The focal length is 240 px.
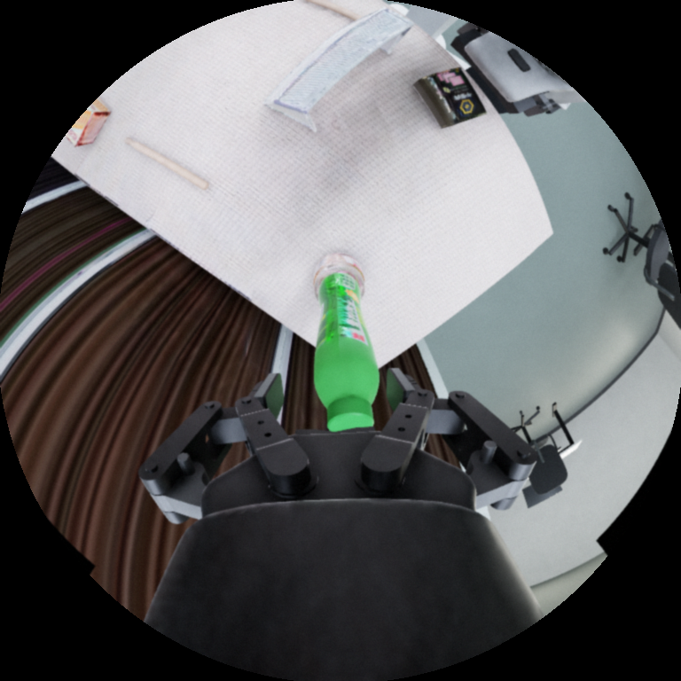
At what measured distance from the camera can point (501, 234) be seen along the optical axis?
0.369m

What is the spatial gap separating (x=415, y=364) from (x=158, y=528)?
0.761 metres

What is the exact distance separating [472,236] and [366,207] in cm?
21.3

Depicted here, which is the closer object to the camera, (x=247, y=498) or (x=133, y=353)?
(x=247, y=498)

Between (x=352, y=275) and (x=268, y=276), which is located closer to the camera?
(x=352, y=275)

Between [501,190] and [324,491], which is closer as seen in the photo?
[324,491]

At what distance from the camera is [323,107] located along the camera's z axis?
0.765 ft

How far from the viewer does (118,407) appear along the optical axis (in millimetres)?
209

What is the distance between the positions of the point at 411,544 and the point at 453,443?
92 millimetres

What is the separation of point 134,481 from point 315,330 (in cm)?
43.6

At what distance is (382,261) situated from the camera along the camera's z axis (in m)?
0.412

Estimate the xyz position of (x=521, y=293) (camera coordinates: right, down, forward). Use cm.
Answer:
(119.5, -30.7, 122.0)

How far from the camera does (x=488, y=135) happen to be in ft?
0.799

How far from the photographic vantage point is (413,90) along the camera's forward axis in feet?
0.679

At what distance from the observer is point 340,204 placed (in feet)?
1.124

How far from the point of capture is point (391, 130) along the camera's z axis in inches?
10.24

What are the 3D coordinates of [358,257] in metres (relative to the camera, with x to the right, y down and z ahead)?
(0.033, -0.149, 0.406)
